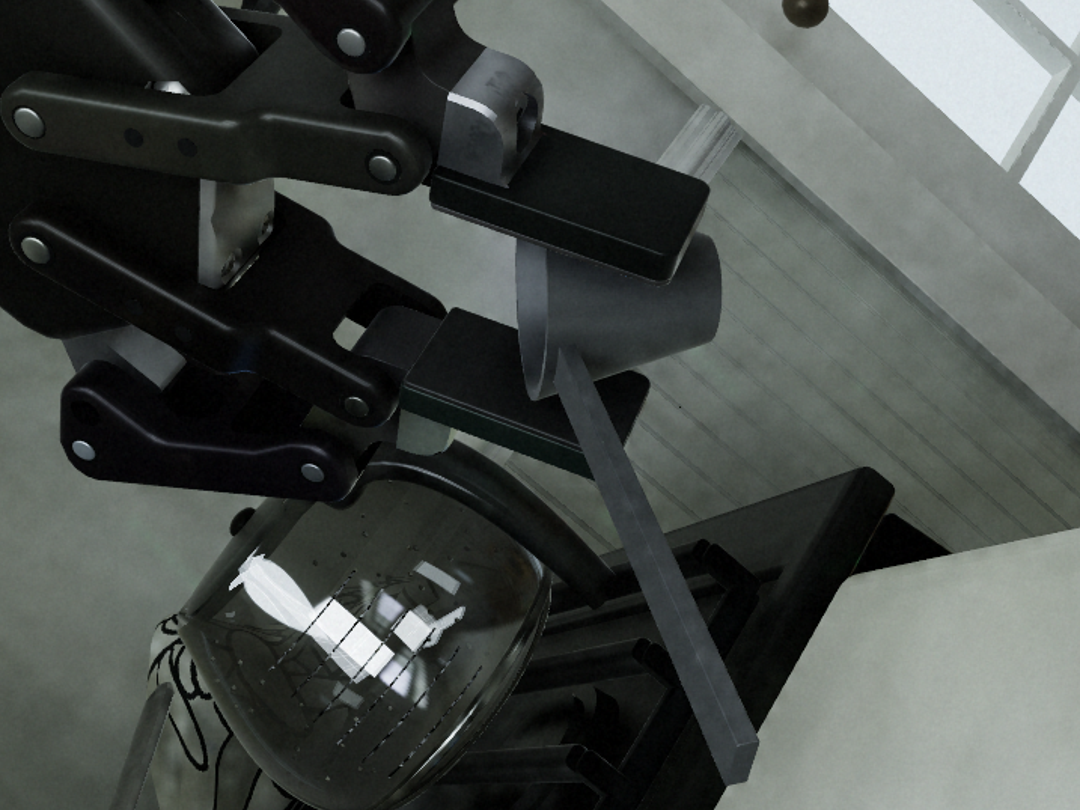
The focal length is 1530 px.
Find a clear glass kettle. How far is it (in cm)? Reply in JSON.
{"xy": [309, 673], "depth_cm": 64.4}
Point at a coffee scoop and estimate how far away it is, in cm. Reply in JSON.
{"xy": [592, 303], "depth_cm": 23.3}
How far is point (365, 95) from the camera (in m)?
0.224
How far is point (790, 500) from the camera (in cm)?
67.2
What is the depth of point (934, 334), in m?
1.697
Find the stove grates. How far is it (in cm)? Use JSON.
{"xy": [552, 762], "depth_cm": 58.6}
